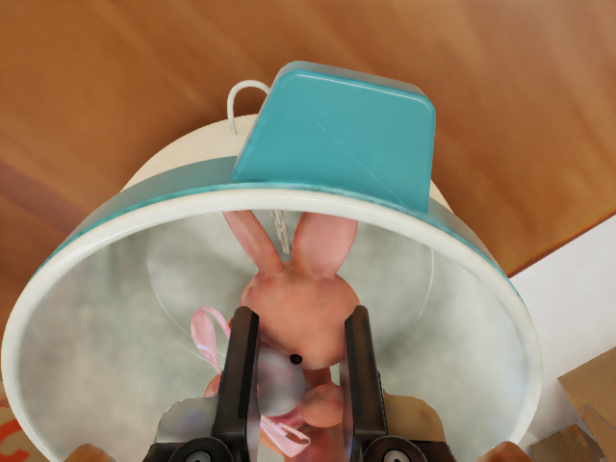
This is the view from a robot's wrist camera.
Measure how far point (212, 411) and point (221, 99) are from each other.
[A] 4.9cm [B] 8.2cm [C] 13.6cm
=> B
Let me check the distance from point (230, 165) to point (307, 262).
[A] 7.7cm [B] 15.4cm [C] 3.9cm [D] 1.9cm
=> C
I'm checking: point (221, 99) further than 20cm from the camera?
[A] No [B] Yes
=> A
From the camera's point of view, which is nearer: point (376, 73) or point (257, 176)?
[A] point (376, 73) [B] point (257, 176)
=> B
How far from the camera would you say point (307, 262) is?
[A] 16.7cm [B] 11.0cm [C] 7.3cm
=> B
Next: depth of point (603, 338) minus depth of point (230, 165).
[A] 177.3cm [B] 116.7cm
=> B
